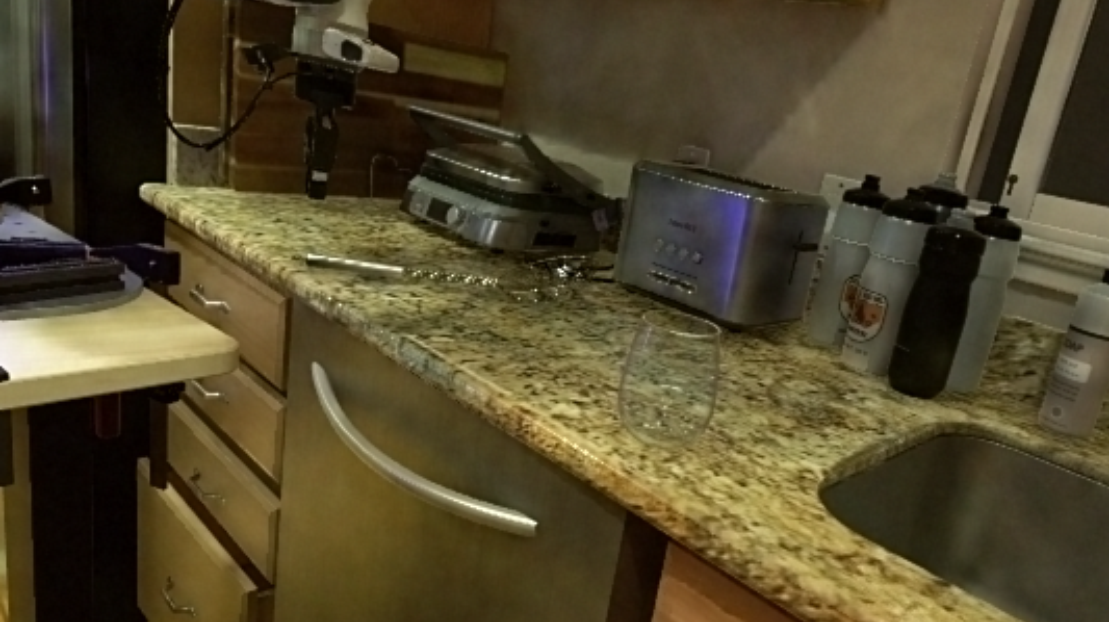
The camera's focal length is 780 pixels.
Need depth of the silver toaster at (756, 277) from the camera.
1.026 meters
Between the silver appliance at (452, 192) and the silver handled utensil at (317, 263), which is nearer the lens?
the silver handled utensil
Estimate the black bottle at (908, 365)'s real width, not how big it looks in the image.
0.071 meters
